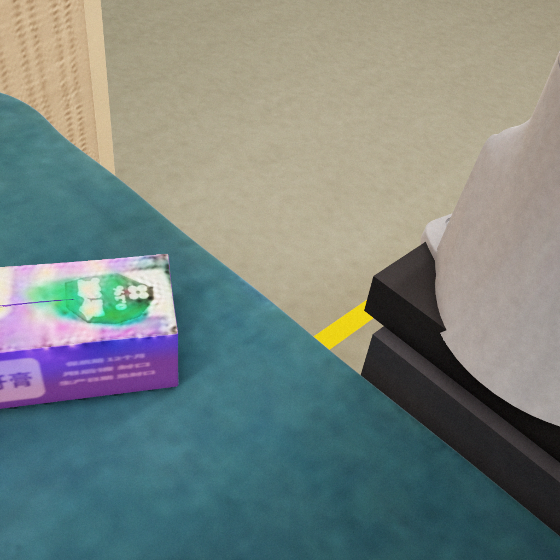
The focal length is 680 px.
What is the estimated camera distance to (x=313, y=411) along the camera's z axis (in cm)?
33.9

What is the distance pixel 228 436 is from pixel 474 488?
4.59 inches

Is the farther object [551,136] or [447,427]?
[447,427]

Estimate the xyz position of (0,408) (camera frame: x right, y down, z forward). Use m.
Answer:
(-0.131, 0.060, 0.321)

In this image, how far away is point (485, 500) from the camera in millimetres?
313

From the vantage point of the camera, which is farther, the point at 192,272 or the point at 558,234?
the point at 192,272

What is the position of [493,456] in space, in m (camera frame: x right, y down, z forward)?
(0.110, 0.091, 0.353)

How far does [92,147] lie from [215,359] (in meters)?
0.974

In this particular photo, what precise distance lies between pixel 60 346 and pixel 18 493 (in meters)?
0.064

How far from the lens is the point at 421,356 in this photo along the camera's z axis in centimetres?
37.4

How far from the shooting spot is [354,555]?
288 mm

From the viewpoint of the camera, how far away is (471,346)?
13.25 inches

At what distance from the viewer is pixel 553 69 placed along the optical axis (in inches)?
11.29

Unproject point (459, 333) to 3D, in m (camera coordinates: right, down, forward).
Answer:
(0.090, 0.027, 0.343)

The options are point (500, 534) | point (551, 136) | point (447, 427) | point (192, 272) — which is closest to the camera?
point (551, 136)

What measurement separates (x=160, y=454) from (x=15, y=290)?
0.338 ft

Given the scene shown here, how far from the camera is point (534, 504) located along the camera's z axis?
34.6 cm

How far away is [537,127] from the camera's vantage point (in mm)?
291

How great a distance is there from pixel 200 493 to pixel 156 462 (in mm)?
26

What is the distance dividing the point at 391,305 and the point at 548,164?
4.81 inches

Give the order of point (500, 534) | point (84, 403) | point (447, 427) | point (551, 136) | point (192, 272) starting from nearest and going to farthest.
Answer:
point (551, 136) → point (500, 534) → point (84, 403) → point (447, 427) → point (192, 272)

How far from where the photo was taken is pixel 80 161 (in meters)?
0.466

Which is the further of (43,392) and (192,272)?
(192,272)
